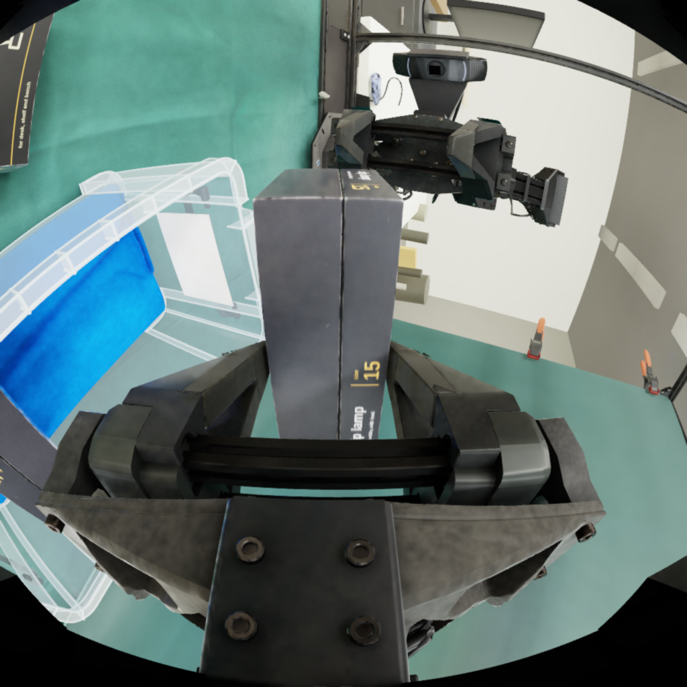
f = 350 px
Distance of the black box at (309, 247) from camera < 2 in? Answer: No
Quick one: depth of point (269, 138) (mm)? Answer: Its depth is about 471 mm.
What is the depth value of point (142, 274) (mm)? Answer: I'd say 313 mm.
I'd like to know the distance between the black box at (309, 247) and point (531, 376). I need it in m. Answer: I get 0.799 m.
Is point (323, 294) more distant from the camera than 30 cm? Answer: No
